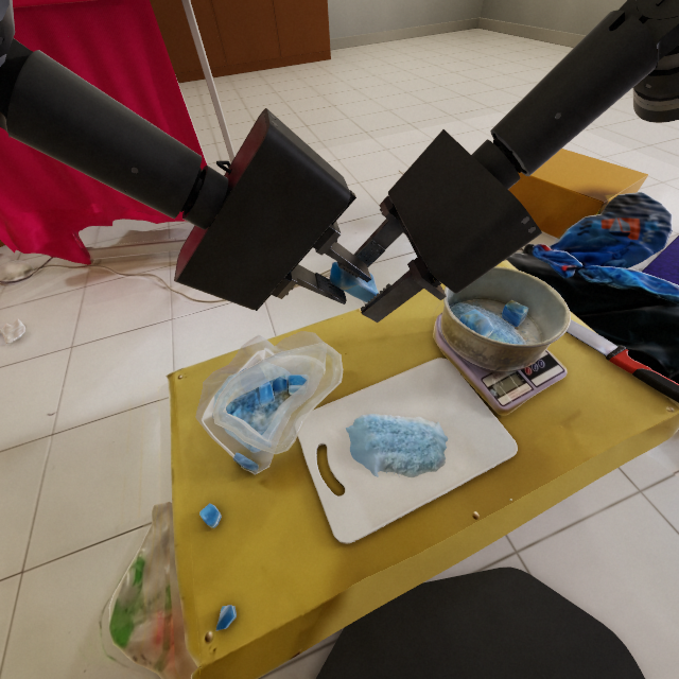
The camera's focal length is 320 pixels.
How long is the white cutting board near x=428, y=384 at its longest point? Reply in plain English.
Around 30.1 cm long.
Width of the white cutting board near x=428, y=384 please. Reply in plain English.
My estimate is 19.7 cm.
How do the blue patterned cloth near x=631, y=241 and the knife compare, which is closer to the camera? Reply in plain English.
Pretty sure it's the knife.
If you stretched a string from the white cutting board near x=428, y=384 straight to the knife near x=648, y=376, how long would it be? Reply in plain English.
roughly 36.3 cm
